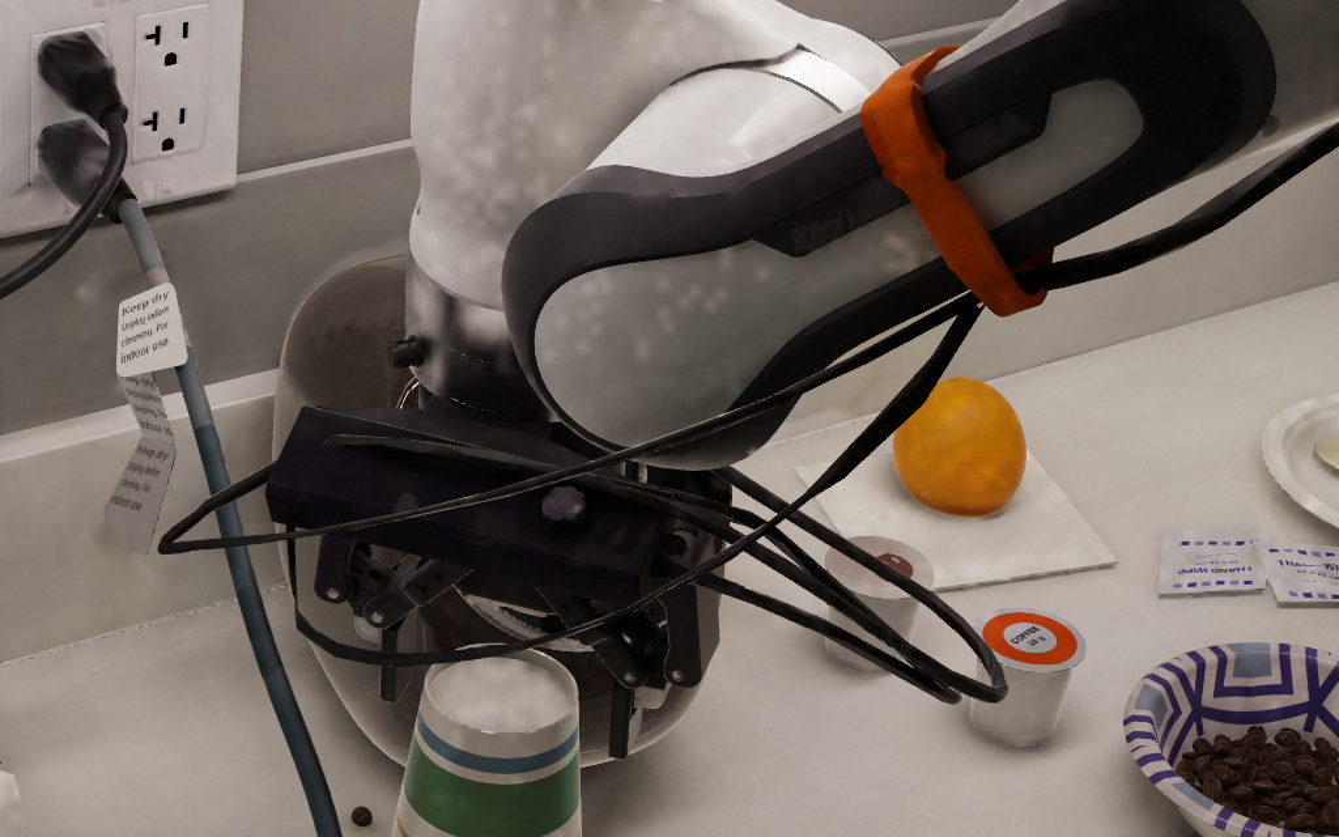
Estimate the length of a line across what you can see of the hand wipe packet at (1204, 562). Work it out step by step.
True size ~ 5.1 cm
Opposite edges: (1158, 562), (1260, 562)
Apparent size = 1260 - 1158 = 102 px
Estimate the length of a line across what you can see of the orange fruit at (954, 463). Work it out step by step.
True size ~ 6.5 cm
Opposite edges: (920, 503), (1008, 402)
Apparent size = sqrt((1008 - 920)**2 + (503 - 402)**2) = 134 px
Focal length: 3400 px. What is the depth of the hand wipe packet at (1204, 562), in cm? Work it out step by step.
Depth = focal length * true size / apparent size = 3400 * 5.1 / 102 = 170.0 cm
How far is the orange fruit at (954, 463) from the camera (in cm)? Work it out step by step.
Depth = focal length * true size / apparent size = 3400 * 6.5 / 134 = 164.9 cm
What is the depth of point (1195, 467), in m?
1.718
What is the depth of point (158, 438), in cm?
131.2
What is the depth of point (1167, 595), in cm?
161.5
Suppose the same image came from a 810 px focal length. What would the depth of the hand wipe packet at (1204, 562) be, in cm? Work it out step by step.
Depth = focal length * true size / apparent size = 810 * 5.1 / 102 = 40.5 cm
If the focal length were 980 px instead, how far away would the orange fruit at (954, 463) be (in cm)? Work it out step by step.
Depth = focal length * true size / apparent size = 980 * 6.5 / 134 = 47.5 cm
